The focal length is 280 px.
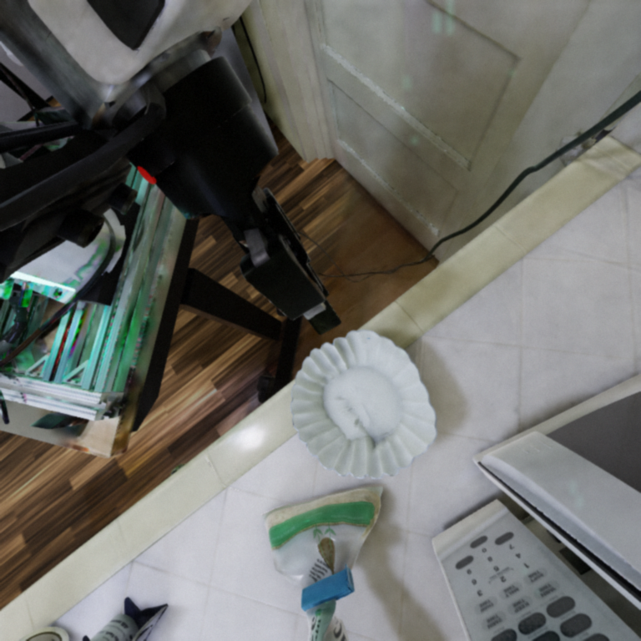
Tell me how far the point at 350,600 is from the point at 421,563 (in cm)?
8.7

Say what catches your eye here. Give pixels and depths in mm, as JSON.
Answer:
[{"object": "printed bag", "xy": [329, 542], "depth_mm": 270}, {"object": "white coffee filters", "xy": [373, 391], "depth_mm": 306}]

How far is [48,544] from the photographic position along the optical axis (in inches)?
52.96

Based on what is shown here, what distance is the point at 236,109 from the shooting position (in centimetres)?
14.2

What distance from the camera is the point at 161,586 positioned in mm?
346

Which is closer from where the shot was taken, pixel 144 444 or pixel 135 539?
pixel 135 539

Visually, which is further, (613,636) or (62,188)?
(613,636)

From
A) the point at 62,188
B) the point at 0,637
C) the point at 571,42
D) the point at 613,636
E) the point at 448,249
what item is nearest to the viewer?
the point at 62,188

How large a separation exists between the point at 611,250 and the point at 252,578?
1.843 ft

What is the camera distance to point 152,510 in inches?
14.31

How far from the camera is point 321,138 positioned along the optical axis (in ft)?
4.49

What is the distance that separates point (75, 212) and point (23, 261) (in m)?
0.03

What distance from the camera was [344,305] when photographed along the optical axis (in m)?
1.31

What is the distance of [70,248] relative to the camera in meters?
0.37

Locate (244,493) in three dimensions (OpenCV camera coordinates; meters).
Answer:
(-0.094, 0.213, 0.349)

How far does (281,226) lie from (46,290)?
1.499 ft

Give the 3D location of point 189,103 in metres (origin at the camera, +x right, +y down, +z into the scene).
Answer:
(-0.059, -0.099, 0.129)

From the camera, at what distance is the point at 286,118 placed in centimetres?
132.2
